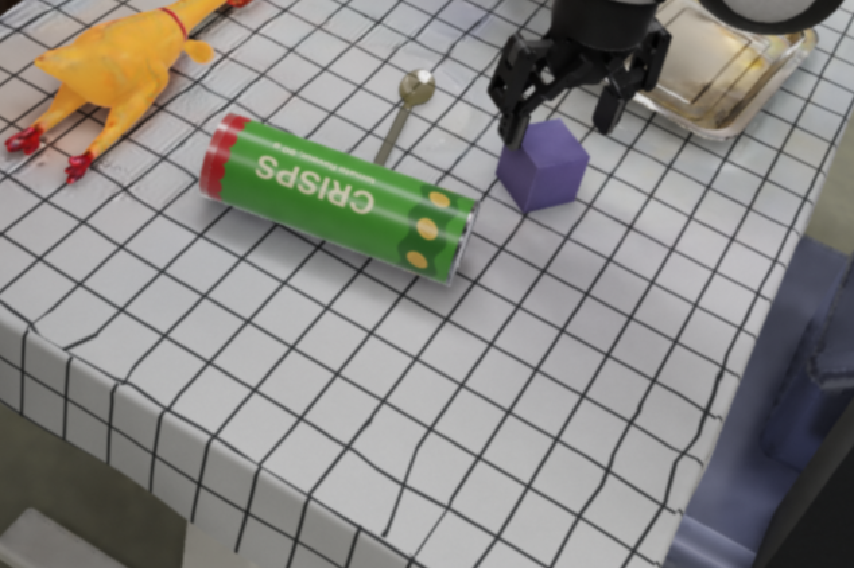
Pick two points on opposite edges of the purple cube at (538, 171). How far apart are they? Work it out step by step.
Physical size ≈ 7.2 cm
Edges: (509, 194), (579, 141)
Size in the image = √((579 - 509)² + (194 - 141)²) = 88 px
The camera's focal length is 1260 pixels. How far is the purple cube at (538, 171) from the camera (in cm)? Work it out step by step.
Distance = focal length × physical size / size in the image = 1260 × 7.2 / 88 = 103.1 cm
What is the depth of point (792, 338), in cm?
150.0
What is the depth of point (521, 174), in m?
1.031
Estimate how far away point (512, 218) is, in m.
1.036
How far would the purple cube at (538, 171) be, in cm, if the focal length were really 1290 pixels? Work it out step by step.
Distance = focal length × physical size / size in the image = 1290 × 7.2 / 88 = 105.5 cm
